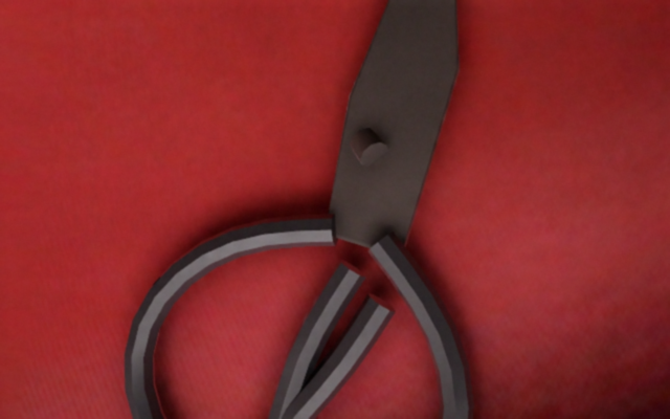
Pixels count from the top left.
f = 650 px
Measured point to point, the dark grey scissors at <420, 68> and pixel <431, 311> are 7.7 centimeters apart.
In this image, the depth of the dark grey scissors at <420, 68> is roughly 20.6 centimeters.
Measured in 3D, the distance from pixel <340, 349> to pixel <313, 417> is 2.5 centimeters.
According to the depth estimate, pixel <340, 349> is 20.3 centimeters from the camera.
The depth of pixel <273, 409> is 20.9 centimeters.
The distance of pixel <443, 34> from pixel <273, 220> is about 8.1 centimeters.
